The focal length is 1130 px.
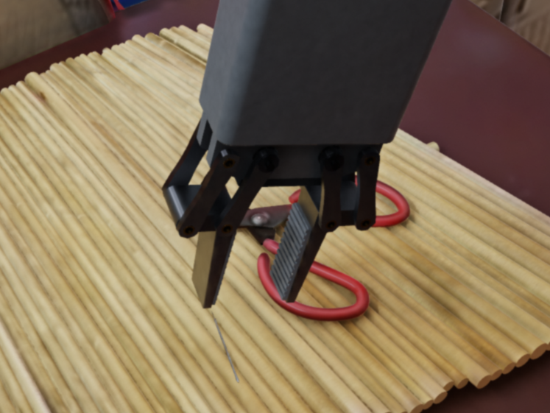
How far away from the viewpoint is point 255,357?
70.3 cm

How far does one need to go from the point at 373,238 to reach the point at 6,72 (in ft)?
1.181

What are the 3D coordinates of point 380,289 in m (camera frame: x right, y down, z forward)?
(0.069, 0.055, 0.748)

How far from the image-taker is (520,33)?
147.3 cm

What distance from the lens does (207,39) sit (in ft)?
3.130

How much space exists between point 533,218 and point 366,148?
0.907ft

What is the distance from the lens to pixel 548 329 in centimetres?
72.1

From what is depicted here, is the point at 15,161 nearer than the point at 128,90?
Yes

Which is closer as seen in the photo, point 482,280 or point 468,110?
point 482,280

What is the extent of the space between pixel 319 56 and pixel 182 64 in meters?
0.431

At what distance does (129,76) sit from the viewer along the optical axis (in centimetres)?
91.4

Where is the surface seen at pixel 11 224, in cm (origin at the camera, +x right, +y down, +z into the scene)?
(-18.4, 1.3, 78.5)

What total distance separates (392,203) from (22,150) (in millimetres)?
276

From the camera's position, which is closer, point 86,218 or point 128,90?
point 86,218

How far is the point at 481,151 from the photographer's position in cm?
88.8

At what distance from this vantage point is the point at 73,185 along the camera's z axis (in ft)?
2.681

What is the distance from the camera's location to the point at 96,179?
0.824 m
